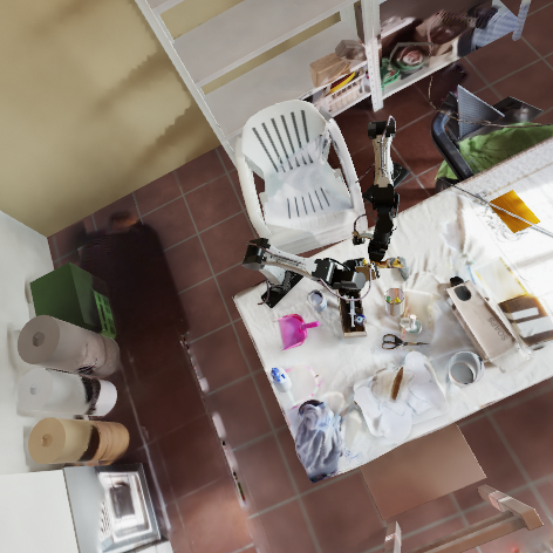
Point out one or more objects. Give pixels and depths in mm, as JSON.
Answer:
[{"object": "white plastic chair", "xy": [268, 147], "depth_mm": 2358}, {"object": "crumpled rag", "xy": [309, 446], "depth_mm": 1846}]

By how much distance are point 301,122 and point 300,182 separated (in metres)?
0.342

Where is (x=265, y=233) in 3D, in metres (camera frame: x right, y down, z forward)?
(-0.056, -0.211, 2.402)

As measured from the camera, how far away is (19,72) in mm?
2228

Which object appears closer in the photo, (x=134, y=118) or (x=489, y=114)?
(x=489, y=114)

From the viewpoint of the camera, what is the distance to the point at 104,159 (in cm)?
297.3

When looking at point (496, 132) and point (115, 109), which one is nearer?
point (496, 132)

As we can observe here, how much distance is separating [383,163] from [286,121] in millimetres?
726

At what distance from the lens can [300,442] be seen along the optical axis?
6.095ft

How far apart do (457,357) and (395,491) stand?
0.682 m

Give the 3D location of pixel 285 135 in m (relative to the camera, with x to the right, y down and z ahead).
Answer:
(0.041, -0.676, 2.329)

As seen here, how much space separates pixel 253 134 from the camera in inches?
89.55

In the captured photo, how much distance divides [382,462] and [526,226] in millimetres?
1092

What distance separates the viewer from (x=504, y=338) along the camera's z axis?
1.768 m

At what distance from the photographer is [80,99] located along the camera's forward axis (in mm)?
2506

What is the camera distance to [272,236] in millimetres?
2423

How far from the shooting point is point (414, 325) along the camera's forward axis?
1.863 meters

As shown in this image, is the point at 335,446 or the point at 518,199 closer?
the point at 335,446
